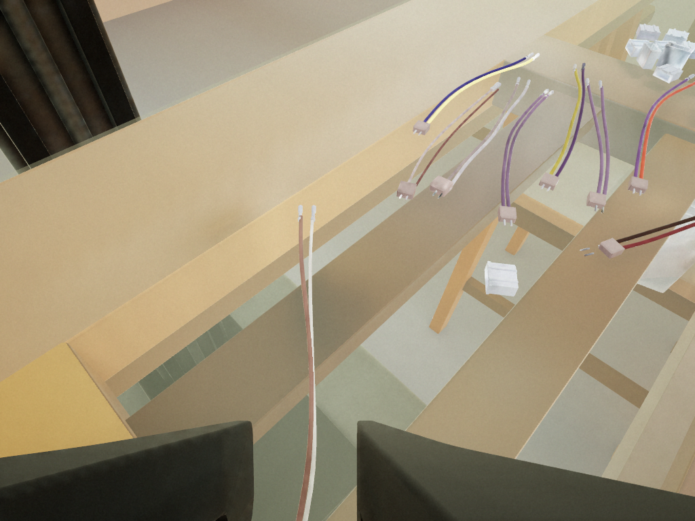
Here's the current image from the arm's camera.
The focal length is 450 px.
Pick the farther one: the loose white housing seen at (649, 57) or pixel (226, 486). The loose white housing seen at (649, 57).
Pick the farther one: pixel (20, 86) or pixel (600, 199). Pixel (20, 86).
Pick the farther one: pixel (2, 41) or pixel (15, 468). Pixel (2, 41).
Pick the farther one: pixel (507, 66) or pixel (87, 134). Pixel (87, 134).
How much distance lies between pixel (600, 199) and the loose white housing seen at (649, 57), point to point? 11.5 centimeters.
